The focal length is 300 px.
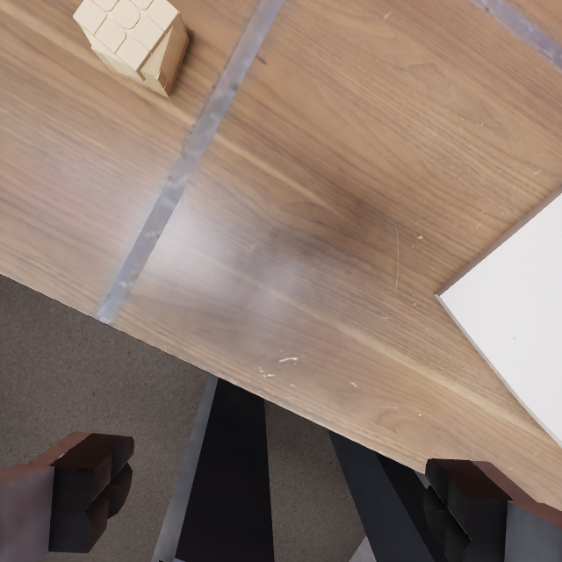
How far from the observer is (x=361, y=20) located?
28.9cm

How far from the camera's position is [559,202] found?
12.62 inches

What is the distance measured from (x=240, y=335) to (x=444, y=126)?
30.5 cm

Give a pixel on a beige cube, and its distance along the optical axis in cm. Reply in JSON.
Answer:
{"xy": [111, 28], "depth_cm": 22.5}

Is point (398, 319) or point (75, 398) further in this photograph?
point (75, 398)

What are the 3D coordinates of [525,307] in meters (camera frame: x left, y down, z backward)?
(-0.273, 0.030, -0.338)

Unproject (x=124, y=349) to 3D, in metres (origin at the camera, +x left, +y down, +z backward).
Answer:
(0.616, 0.271, -1.191)

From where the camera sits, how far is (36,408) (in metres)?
1.196

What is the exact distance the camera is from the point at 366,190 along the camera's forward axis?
31.5 centimetres

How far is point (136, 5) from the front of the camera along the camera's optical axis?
0.224 meters

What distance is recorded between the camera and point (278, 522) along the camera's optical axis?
1.376m

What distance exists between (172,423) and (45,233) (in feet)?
3.859

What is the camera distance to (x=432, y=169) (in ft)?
1.041

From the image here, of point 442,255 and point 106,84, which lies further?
point 442,255

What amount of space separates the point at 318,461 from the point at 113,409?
89.6cm

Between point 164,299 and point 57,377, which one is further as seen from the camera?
point 57,377

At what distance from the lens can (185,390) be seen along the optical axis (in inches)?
48.78

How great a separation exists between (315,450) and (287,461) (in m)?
0.133
